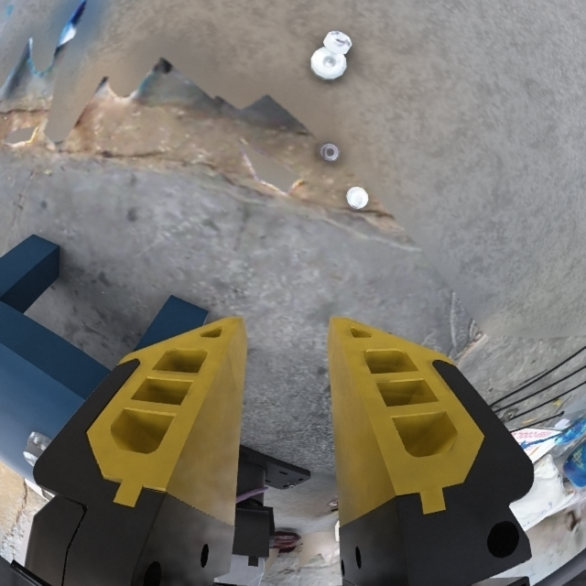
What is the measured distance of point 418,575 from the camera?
2.4 cm

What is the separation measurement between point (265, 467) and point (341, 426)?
1.116 ft

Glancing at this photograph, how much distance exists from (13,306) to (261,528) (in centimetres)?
31.2

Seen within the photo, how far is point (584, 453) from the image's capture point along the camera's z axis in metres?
0.43

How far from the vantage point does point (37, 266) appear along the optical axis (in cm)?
17.9

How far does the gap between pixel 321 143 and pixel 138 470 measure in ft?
0.62

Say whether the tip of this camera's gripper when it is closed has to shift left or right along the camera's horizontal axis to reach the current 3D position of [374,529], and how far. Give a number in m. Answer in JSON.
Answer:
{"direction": "right", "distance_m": 0.016}

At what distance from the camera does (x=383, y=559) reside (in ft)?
0.11

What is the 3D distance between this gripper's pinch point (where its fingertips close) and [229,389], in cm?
2.9

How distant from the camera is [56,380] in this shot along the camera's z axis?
99mm

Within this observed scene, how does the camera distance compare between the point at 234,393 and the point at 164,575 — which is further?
the point at 234,393

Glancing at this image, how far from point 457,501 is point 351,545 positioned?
0.133 ft

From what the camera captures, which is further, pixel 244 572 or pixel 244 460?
pixel 244 460

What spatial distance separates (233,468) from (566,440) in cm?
77.0

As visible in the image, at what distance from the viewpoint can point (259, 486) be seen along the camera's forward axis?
323mm

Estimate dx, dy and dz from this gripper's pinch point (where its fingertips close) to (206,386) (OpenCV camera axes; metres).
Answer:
(-0.015, 0.007, -0.038)

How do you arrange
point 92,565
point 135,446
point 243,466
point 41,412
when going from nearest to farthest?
point 92,565
point 135,446
point 41,412
point 243,466

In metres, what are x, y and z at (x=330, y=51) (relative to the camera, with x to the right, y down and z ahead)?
(0.022, -0.143, 0.139)

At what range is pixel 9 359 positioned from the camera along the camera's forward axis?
0.09m

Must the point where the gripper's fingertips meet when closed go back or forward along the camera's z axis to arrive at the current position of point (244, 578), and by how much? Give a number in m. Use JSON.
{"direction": "forward", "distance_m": 0.104}

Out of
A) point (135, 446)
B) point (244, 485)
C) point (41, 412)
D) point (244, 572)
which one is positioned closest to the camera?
point (135, 446)

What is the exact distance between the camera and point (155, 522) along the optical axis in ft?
0.09

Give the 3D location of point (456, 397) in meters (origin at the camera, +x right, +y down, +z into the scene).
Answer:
(0.032, 0.021, 0.051)

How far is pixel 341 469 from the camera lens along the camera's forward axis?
0.07 meters

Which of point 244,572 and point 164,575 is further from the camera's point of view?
point 244,572

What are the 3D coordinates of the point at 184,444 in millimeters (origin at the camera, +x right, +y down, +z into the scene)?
(-17, 24, 42)
